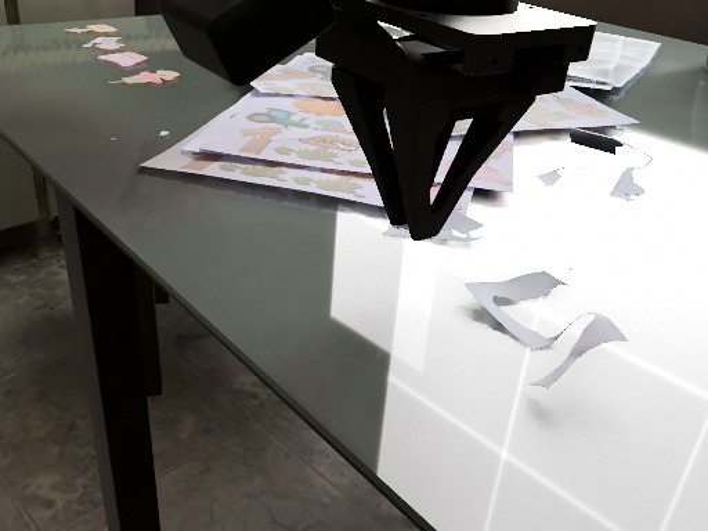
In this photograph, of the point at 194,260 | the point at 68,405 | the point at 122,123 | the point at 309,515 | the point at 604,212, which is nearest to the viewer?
the point at 194,260

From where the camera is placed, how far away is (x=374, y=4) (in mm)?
258

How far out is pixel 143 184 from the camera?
0.429 meters

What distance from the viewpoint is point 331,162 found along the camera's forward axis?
46.4cm

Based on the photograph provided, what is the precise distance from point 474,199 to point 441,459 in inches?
9.10

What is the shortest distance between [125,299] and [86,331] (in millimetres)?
62

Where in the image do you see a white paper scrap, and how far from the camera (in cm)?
(538, 281), 34.9 cm

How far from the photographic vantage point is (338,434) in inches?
9.90

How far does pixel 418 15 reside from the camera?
0.243 m

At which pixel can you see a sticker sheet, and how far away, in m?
(253, 119), 0.526 m

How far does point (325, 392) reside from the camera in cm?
27.1

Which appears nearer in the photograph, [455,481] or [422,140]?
[455,481]

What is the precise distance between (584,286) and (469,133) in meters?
0.110

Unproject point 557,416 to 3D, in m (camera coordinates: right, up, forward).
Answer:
(0.078, -0.058, 0.268)

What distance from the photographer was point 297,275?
346mm

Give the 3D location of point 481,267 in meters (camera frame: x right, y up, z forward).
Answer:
(0.067, -0.001, 0.366)

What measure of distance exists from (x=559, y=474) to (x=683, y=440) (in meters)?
0.056

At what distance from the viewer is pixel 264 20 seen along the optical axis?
0.683ft
